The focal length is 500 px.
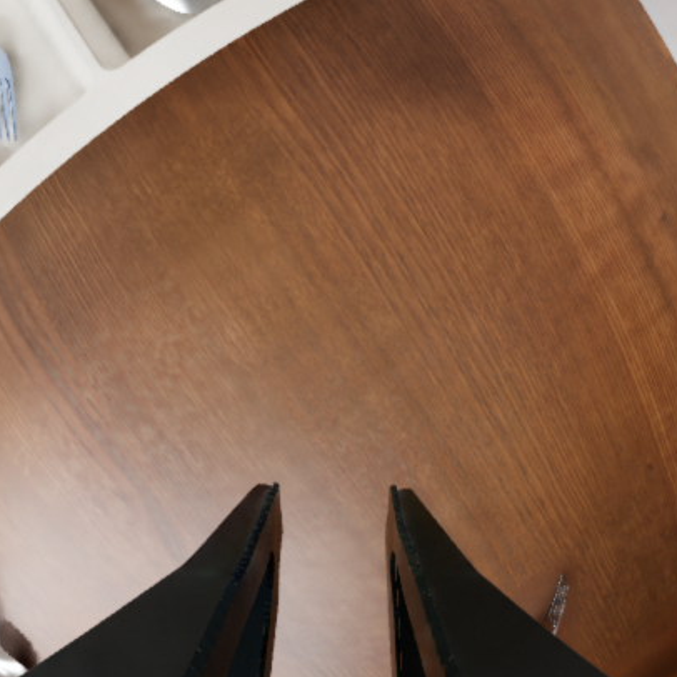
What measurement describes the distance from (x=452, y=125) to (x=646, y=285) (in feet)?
0.485

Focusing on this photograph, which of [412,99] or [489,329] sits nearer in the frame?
[412,99]

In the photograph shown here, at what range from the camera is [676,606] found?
1.027 ft

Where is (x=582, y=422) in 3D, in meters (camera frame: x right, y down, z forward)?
(0.141, 0.049, 0.265)

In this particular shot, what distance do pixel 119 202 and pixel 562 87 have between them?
0.776 ft

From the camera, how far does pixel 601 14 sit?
22.7 cm

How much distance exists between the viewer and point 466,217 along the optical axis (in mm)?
236

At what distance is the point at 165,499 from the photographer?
24.0 centimetres

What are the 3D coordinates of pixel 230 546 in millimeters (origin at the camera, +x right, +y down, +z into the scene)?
(-16, 30, 68)

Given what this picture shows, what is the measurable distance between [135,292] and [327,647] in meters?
0.234

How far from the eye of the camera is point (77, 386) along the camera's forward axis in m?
0.225

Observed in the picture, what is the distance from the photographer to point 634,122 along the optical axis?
0.787 feet

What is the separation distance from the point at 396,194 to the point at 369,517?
0.166m

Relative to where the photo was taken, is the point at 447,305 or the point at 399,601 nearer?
the point at 399,601

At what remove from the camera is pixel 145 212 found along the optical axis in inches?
8.52

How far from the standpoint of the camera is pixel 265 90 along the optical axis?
21.4 centimetres

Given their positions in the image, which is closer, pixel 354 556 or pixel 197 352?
pixel 197 352
